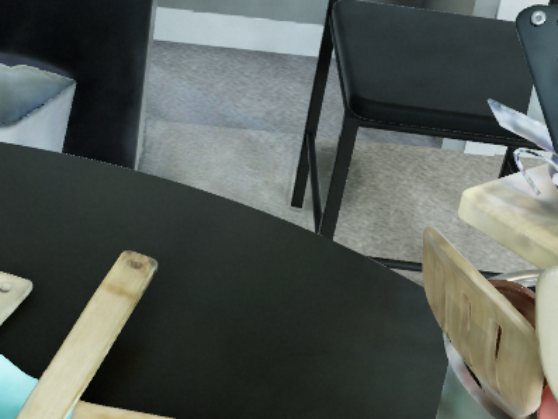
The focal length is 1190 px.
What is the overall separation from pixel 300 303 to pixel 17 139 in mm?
1391

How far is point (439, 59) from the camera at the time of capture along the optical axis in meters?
2.02

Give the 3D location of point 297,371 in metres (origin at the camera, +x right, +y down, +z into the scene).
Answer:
(0.011, 0.098, 0.716)

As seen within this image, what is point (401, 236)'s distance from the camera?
242.5cm

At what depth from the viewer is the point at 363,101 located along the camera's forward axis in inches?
72.14

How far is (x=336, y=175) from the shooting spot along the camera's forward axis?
6.215ft

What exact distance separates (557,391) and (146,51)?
1.90 meters

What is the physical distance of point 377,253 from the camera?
2353 millimetres

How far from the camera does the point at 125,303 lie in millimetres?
700

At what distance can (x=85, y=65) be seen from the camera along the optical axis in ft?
7.21

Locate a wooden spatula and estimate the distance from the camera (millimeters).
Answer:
(128, 288), 711 millimeters

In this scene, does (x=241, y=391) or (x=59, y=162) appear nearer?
(x=241, y=391)

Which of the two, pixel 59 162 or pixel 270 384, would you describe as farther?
pixel 59 162

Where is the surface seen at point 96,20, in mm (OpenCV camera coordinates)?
(-328, -339, 2144)

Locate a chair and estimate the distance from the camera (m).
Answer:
[370,40], 2.060 m

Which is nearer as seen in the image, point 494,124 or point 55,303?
point 55,303

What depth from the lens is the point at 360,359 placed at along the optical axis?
736mm

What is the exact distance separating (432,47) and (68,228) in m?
1.35

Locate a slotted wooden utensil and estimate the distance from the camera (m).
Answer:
(447, 269), 0.384 m

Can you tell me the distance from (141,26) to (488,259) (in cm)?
82.9
